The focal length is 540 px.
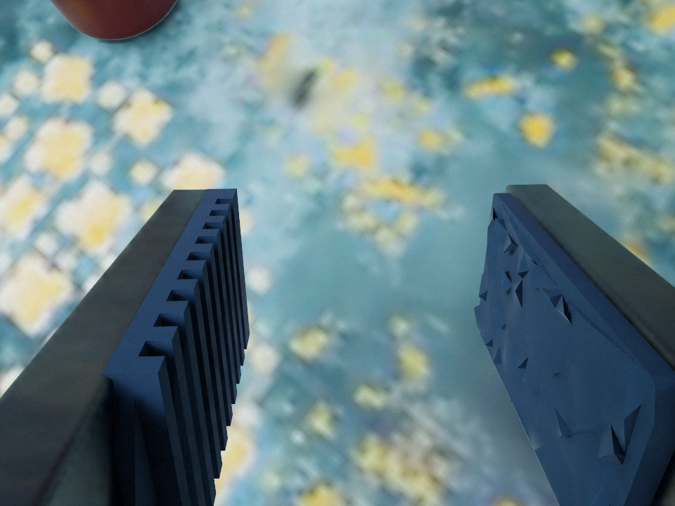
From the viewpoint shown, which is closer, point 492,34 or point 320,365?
point 320,365

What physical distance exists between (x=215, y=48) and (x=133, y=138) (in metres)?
0.042

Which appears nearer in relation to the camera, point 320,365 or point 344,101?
point 320,365

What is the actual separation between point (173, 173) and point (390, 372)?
93 millimetres

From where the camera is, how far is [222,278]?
63 millimetres

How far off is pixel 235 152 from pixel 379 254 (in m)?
0.058

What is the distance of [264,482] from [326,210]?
0.261ft

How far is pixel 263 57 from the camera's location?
18.3 centimetres

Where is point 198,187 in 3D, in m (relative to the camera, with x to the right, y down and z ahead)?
(-0.044, -0.021, 0.173)

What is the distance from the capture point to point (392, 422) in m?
0.149

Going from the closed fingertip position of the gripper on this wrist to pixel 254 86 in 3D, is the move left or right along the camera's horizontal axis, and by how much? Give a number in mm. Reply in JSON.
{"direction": "left", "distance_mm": 31}

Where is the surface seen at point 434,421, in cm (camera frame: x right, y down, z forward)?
(2.6, 4.6, 14.8)

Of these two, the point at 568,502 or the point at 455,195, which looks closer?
the point at 568,502

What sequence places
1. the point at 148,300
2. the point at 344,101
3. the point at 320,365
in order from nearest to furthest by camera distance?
the point at 148,300 → the point at 320,365 → the point at 344,101

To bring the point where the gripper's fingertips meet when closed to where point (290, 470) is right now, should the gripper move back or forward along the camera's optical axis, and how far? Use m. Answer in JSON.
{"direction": "forward", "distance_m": 0.068}

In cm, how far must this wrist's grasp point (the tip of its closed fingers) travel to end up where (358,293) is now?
7.9

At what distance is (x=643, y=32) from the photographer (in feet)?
0.562

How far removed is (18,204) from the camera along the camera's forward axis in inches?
7.03

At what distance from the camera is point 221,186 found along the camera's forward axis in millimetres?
172

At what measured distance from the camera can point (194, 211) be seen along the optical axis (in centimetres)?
6.8

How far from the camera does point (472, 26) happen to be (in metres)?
0.178

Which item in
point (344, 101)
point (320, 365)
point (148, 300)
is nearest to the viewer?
point (148, 300)

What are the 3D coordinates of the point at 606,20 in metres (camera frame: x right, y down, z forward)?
(0.085, -0.074, 0.174)

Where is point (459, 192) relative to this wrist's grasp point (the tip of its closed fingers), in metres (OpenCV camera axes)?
(0.033, -0.020, 0.083)

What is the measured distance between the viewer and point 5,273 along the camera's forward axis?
17.3 cm

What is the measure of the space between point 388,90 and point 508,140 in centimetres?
4.1

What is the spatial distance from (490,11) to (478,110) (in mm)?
36
